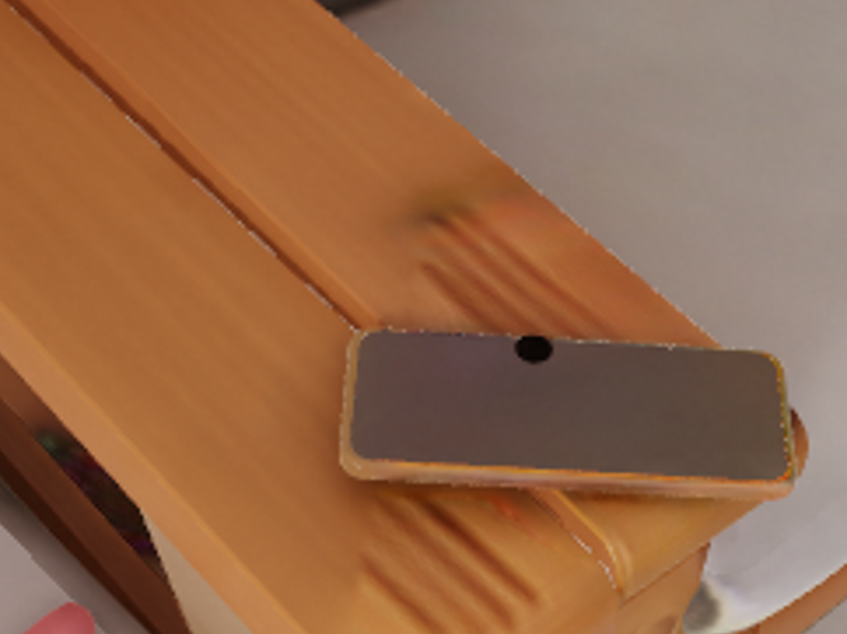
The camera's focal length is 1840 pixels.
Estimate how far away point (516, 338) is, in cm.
78.9
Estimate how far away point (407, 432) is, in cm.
74.8
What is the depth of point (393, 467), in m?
0.737
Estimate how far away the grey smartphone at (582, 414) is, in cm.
76.4
